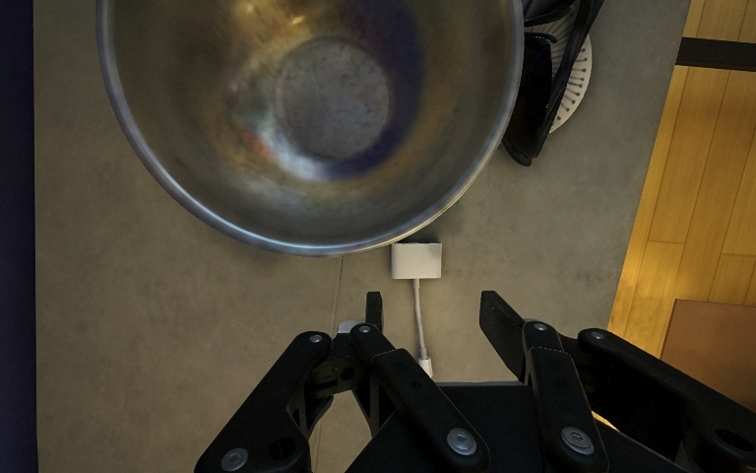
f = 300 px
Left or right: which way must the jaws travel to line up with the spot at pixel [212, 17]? left
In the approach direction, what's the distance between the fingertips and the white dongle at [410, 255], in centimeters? 5.9
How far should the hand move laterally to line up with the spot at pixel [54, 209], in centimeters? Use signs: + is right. -26.0
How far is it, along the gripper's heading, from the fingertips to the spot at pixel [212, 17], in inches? 2.0
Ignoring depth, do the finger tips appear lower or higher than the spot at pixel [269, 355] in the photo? higher
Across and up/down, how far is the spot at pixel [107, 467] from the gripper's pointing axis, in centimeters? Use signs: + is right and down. (-24.9, 16.6)
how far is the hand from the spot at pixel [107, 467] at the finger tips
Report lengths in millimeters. 303
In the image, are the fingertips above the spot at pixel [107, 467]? yes
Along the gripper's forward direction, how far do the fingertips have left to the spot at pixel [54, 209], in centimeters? 6.7
